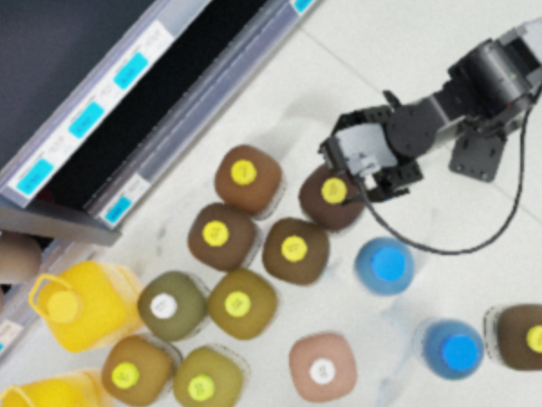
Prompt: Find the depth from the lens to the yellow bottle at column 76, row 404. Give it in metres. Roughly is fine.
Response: approximately 1.2 meters

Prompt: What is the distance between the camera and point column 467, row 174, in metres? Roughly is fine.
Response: approximately 1.4 meters

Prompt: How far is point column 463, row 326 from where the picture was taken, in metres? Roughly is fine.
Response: approximately 1.2 meters

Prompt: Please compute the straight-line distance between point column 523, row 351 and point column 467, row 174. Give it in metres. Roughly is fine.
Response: approximately 0.3 meters

